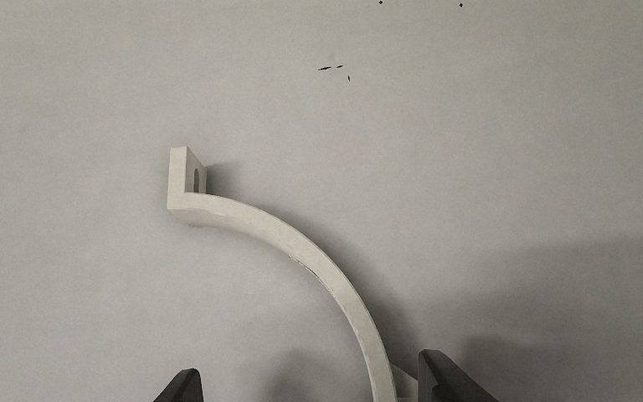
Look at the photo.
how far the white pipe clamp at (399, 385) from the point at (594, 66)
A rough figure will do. They're about 12 centimeters apart.
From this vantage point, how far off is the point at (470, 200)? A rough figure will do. It's roughly 15 centimeters from the lens.
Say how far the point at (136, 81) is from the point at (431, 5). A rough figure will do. Roughly 11 centimeters in a straight line.
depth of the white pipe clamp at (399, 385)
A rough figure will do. The camera is 13 centimeters from the white pipe clamp at (399, 385).
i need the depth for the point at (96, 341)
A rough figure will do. Close to 15 centimeters.
